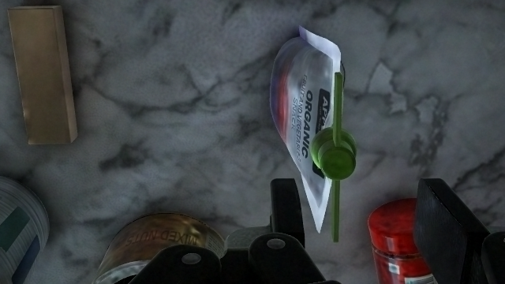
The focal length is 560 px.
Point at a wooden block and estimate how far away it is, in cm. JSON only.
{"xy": [43, 65], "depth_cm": 30.2}
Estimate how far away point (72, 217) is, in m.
0.349
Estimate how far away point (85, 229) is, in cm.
35.2
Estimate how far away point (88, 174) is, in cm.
34.0
